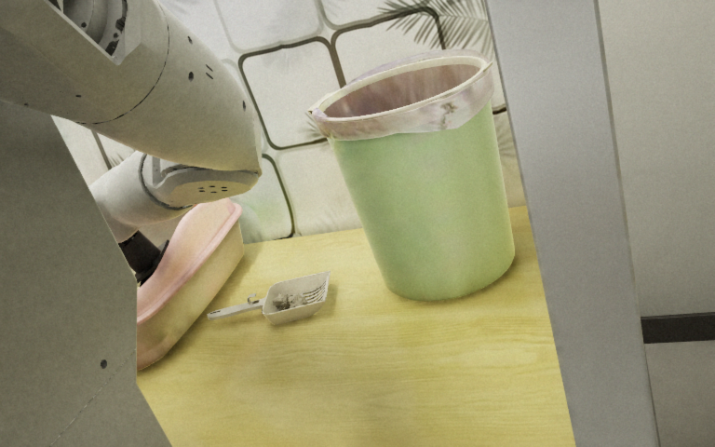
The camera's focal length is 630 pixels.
What's the range from the camera to the litter scoop at [299, 285]?
109 centimeters from the camera.

Measure the bin liner bag at [467, 102] to the surface at [517, 295], straight line.
Roughly 29 centimeters.

Need to know if the green trash bin at [449, 228] is further from the camera than the surface at [273, 108]. True or false?
False

In this picture, how far from the camera is the surface at [556, 326]?
Maybe 45 centimeters.

Let me know the depth of the bin liner bag at [467, 102].
82 centimeters from the camera.

